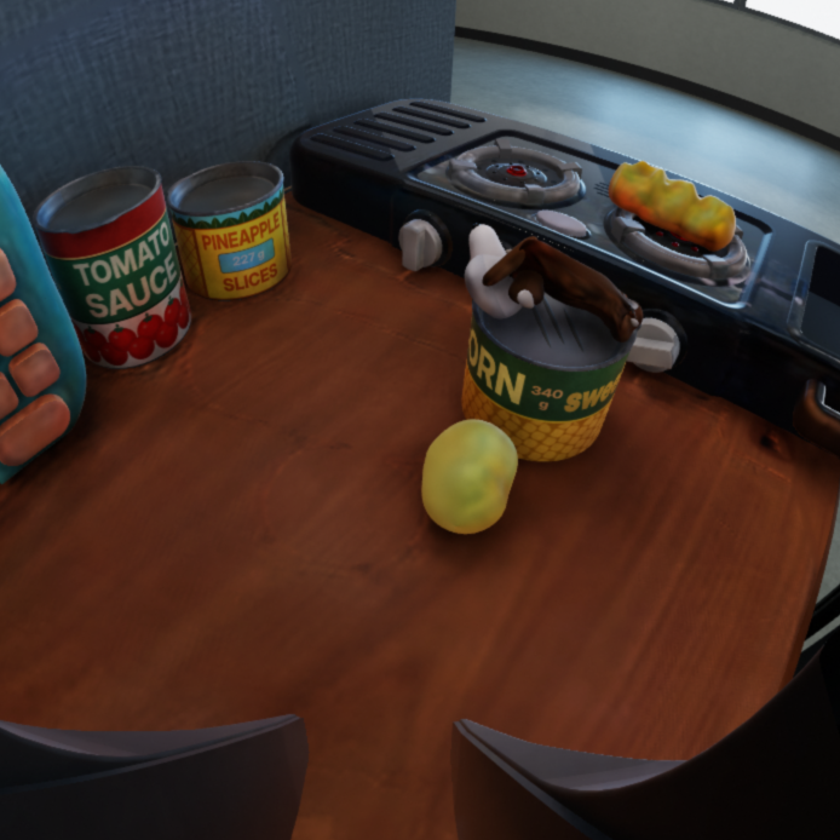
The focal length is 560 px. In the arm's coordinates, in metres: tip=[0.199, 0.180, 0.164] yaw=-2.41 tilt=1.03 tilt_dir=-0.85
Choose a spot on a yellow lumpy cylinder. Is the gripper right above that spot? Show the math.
Yellow lumpy cylinder: pixel (638, 194)
Going straight down, the gripper lands at: (384, 773)
Offset right in the image ≈ 0.132 m
Offset up in the image ≈ 0.259 m
Image right, in the arm's axes = (cos(yaw), sin(yaw)) = (cos(-2.41), sin(-2.41)) = (-0.744, -0.668)
Image up, in the arm's axes = (-sin(yaw), cos(yaw)) = (0.668, -0.744)
Move = offset right · image right + offset up · image up = 0.132 · (-0.744, -0.668) + 0.259 · (0.668, -0.744) = (0.075, -0.281) m
New position = tip + move = (0.199, 0.180) + (0.075, -0.281) = (0.274, -0.101) m
Distance to move = √(0.075² + (-0.281)²) = 0.291 m
Lined up (within 0.02 m)? 0.291 ≥ 0.02, so no
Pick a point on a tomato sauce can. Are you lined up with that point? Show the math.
Tomato sauce can: pixel (103, 264)
Going straight down, the gripper lands at: (384, 773)
Offset right in the image ≈ -0.132 m
Offset up in the image ≈ 0.175 m
Image right, in the arm's axes = (cos(yaw), sin(yaw)) = (cos(-2.41), sin(-2.41)) = (-0.744, -0.668)
Image up, in the arm's axes = (-sin(yaw), cos(yaw)) = (0.668, -0.744)
Move = offset right · image right + offset up · image up = -0.132 · (-0.744, -0.668) + 0.175 · (0.668, -0.744) = (0.215, -0.042) m
New position = tip + move = (0.199, 0.180) + (0.215, -0.042) = (0.414, 0.138) m
Distance to move = √(0.215² + (-0.042)²) = 0.219 m
Lined up (within 0.02 m)? 0.219 ≥ 0.02, so no
